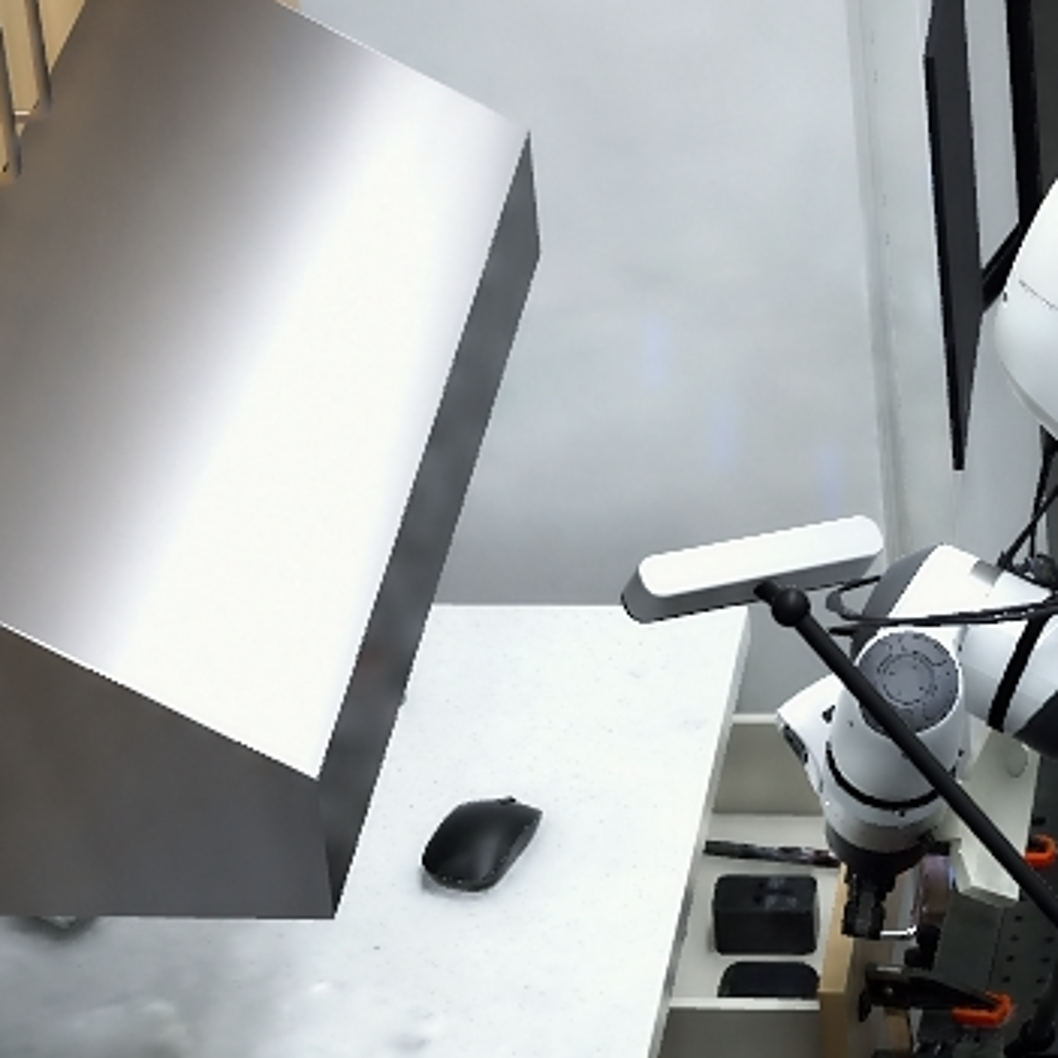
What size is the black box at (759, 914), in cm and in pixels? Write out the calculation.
Real size ~ 7.9 cm
Endpoints: (712, 914), (819, 914)
Size in pixels = 819 - 712 = 107 px
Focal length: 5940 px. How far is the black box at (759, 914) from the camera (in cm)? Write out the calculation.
Depth = focal length * real size / size in pixels = 5940 * 7.9 / 107 = 438.6 cm
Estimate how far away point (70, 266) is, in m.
3.409
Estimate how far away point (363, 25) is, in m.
4.380
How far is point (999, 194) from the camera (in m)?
4.976
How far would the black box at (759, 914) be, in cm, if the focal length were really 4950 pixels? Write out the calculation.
Depth = focal length * real size / size in pixels = 4950 * 7.9 / 107 = 365.5 cm
